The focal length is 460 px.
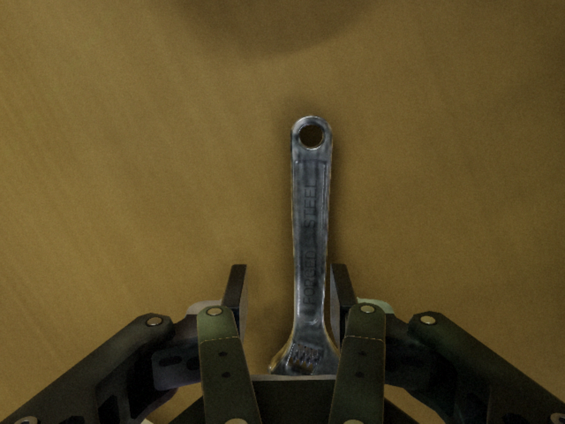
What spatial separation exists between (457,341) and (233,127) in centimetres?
11.6

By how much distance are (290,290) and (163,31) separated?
121 millimetres

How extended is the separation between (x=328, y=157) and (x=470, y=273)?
84 mm

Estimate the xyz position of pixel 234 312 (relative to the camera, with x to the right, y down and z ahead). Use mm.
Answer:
(-17, 35, 159)

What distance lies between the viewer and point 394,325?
0.152 metres

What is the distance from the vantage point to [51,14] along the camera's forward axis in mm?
179

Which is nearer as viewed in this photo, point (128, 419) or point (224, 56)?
point (128, 419)

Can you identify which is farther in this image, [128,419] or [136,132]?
[136,132]

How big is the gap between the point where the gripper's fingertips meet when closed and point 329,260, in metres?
0.022

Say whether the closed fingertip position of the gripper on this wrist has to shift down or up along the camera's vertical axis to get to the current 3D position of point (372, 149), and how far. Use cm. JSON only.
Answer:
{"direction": "up", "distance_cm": 5.7}

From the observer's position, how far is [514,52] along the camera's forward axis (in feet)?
0.579

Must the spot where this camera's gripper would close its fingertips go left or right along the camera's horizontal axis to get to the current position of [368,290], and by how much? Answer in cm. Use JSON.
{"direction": "right", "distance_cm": 3.6}

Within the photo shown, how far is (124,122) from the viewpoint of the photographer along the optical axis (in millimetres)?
190

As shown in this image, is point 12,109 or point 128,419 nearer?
point 128,419

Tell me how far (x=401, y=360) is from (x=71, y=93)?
0.162 meters

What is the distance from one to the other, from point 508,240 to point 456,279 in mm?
28

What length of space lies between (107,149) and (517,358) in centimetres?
20.9

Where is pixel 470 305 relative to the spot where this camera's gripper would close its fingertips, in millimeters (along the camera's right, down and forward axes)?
(83, 11, 10)

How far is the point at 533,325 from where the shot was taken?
8.30 inches

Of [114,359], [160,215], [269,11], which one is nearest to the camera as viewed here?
[114,359]

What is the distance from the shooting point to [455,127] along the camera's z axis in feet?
0.610

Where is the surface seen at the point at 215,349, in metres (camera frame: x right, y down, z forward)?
(-0.018, 0.037, 0.124)

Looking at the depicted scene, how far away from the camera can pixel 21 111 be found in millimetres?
191

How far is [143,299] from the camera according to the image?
0.214 metres

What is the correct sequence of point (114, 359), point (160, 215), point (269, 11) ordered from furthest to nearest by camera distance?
point (160, 215) > point (269, 11) > point (114, 359)

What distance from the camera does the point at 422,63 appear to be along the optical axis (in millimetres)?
179

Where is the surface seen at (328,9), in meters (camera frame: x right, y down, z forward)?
(0.018, -0.077, 0.175)
